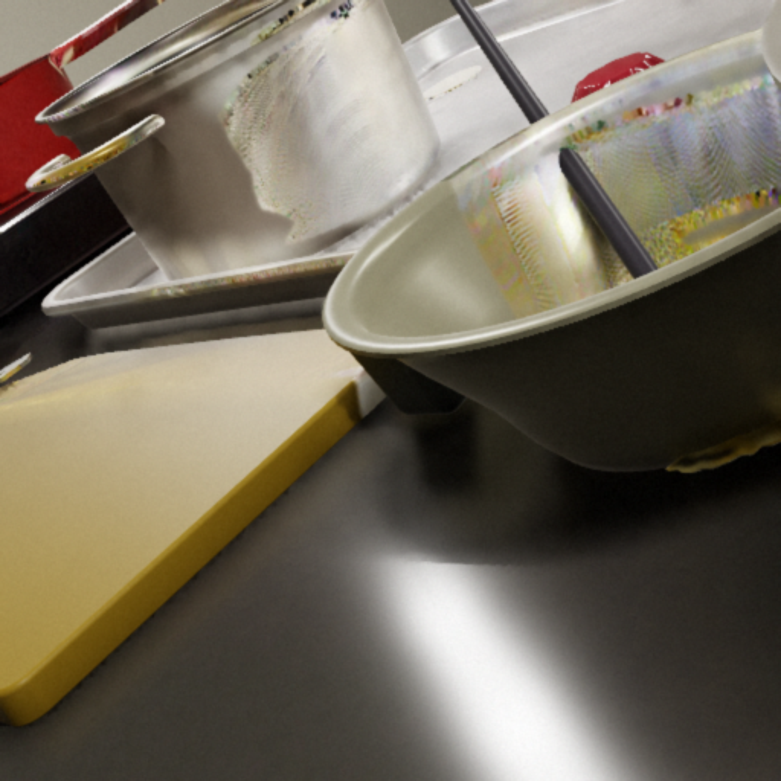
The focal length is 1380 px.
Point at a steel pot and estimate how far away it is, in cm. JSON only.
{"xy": [157, 127], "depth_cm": 64.5}
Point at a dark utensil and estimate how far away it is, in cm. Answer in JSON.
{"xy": [620, 228], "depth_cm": 40.0}
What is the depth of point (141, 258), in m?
0.848
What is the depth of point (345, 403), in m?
0.470
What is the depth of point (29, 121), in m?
0.977
